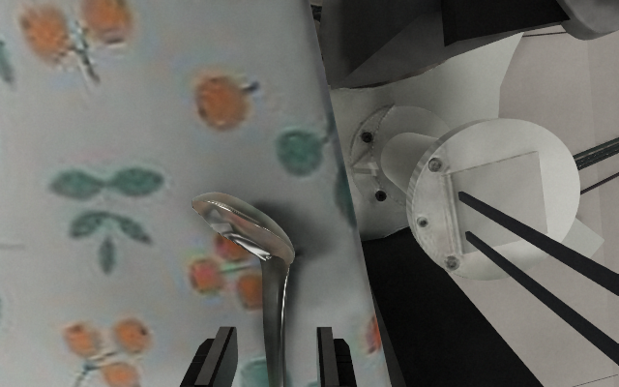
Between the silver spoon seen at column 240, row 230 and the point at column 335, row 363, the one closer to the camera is the point at column 335, row 363.
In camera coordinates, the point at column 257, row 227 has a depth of 160 mm.
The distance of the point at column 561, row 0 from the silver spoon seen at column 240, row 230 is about 168 mm.
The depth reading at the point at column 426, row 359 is 438 mm.
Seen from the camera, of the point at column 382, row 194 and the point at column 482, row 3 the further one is the point at column 382, row 194.
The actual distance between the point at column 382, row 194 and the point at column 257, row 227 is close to 672 mm.
